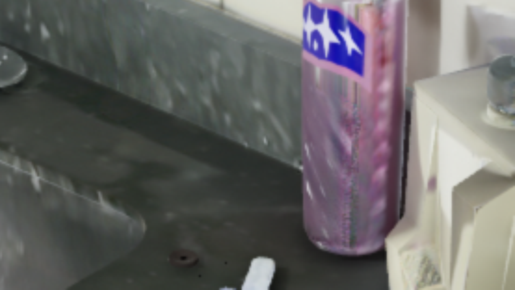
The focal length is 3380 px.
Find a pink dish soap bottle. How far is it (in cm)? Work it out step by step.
Pixel: (363, 132)
Opposite edges: (303, 75), (404, 77)
Apparent span = √((404 - 303)² + (77 - 75)²) = 101 px
True span ≈ 5.9 cm
Distance = focal length · true span / apparent span = 3380 · 5.9 / 101 = 197.4 cm
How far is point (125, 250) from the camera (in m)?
2.086
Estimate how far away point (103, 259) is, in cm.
210.3
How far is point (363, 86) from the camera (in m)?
1.951
